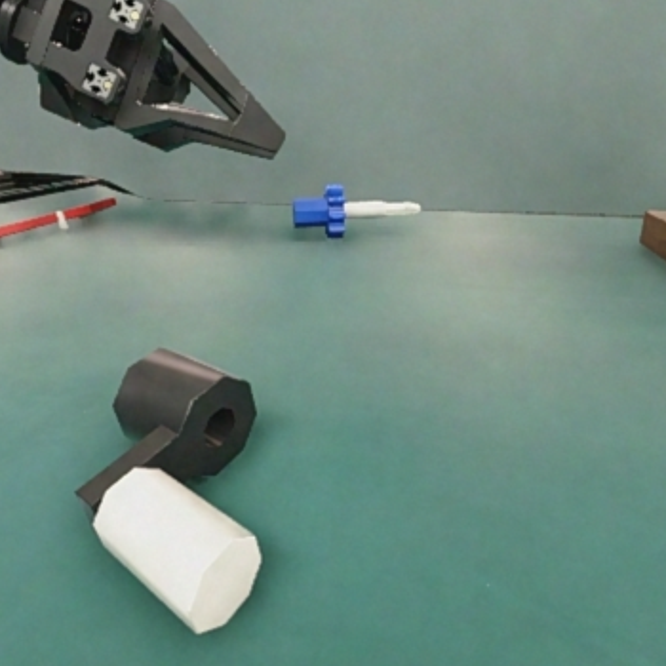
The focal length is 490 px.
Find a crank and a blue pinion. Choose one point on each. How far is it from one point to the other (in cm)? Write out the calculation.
Crank: at (156, 398), depth ~ 10.6 cm
Blue pinion: at (305, 215), depth ~ 30.8 cm
Gap in the image plane ~ 7.1 cm
Depth gap = 30.8 - 10.6 = 20.2 cm
Distance = sqrt(gap in the image plane**2 + depth gap**2) = sqrt(7.1**2 + 20.2**2) = 21.4 cm
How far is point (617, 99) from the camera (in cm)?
35.7
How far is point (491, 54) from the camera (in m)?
0.38
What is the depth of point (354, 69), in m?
0.41
